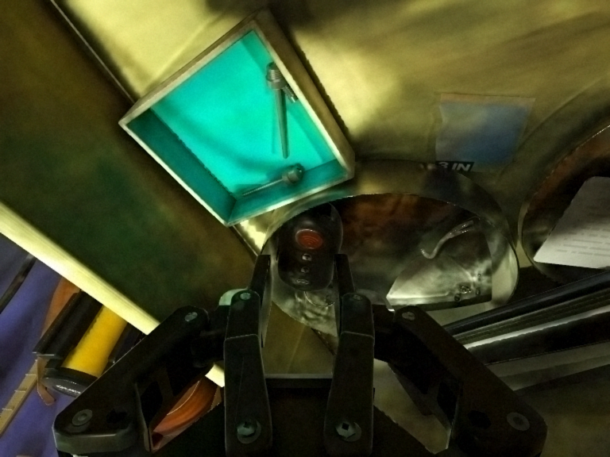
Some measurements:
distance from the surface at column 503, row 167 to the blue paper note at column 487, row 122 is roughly 0.026 m
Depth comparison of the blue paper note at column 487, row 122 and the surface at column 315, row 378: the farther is the blue paper note at column 487, row 122.
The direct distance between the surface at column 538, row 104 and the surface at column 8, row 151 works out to 0.179 m.
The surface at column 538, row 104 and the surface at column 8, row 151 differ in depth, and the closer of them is the surface at column 8, row 151.
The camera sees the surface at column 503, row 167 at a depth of 0.156 m.
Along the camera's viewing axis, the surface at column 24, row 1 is 0.124 m out.
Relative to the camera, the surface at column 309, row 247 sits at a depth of 0.179 m.
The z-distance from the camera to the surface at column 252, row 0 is 0.124 m.
